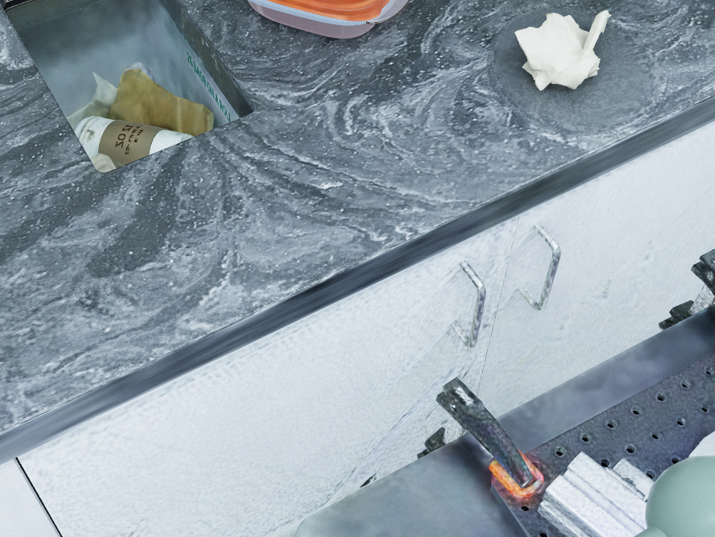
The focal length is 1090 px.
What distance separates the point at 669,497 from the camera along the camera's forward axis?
344mm

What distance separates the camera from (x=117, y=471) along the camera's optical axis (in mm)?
917

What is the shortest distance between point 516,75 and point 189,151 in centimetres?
29.2

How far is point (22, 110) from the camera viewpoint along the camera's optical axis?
0.927m

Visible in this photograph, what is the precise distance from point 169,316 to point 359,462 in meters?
0.443

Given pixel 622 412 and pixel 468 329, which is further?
pixel 468 329

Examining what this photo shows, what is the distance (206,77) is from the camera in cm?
116.5

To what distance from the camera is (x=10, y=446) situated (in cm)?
77.8

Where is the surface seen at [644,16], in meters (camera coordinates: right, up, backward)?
(0.260, 0.228, -1.004)

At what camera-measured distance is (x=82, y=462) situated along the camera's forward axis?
875 mm

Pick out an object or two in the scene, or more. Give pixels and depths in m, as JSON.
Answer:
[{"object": "food container", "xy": [285, 13], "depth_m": 0.963}, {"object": "crumpled paper", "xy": [550, 50], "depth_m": 0.934}]

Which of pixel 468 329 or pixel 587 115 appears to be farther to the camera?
pixel 468 329

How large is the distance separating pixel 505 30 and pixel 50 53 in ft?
1.846

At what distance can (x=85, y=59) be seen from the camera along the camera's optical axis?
129.9 centimetres

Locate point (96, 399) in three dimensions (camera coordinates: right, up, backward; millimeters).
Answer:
(-191, -96, -791)

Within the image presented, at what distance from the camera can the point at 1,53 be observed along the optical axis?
37.96 inches

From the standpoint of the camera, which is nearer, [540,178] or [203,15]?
[540,178]

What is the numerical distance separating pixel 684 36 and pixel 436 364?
0.386 meters
